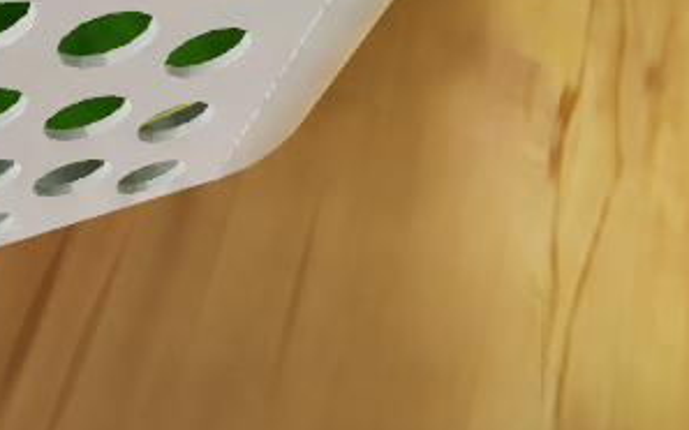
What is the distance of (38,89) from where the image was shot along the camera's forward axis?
7.9 cm

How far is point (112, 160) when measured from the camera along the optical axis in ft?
0.330

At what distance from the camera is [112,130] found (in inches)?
3.68

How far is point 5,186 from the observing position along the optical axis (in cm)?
9.6

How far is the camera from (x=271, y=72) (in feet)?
0.315

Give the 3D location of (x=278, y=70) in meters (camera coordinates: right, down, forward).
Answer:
(-0.007, -0.015, 0.096)

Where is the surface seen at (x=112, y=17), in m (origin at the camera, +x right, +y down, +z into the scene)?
(-0.026, -0.022, 0.107)

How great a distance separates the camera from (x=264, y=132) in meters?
0.112

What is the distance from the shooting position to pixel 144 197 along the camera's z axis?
0.116 meters

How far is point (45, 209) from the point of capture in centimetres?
10.6

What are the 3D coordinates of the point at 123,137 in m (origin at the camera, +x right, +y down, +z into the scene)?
(-0.022, -0.008, 0.096)

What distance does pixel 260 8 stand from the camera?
0.269ft
